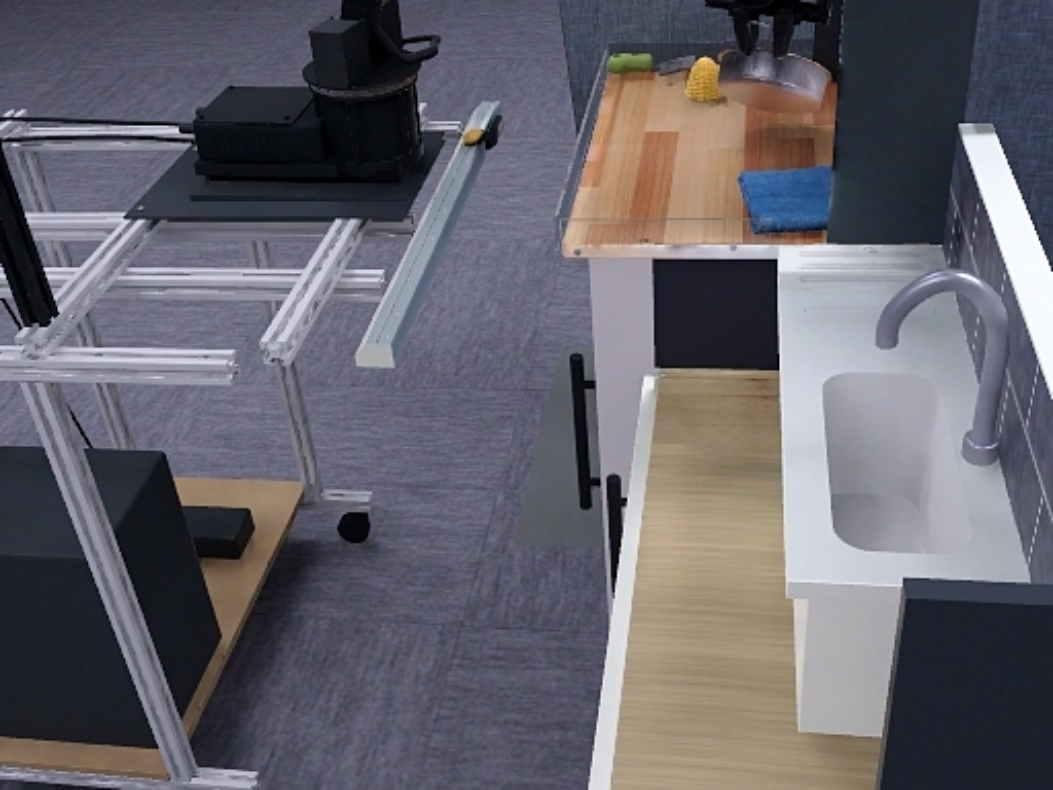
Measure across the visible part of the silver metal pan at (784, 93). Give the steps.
Actual span ≈ 8.9 cm
Opposite edges: (732, 49), (812, 110)
Apparent span = √((812 - 732)² + (110 - 49)²) = 101 px
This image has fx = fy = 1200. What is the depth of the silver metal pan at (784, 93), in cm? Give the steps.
Distance from the camera = focal length · actual span / apparent span = 1200 · 8.9 / 101 = 105.7 cm
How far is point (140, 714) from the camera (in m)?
1.185
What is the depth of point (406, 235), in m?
1.065
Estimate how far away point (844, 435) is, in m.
0.798
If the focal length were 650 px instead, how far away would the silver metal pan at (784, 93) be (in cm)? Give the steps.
Distance from the camera = focal length · actual span / apparent span = 650 · 8.9 / 101 = 57.3 cm
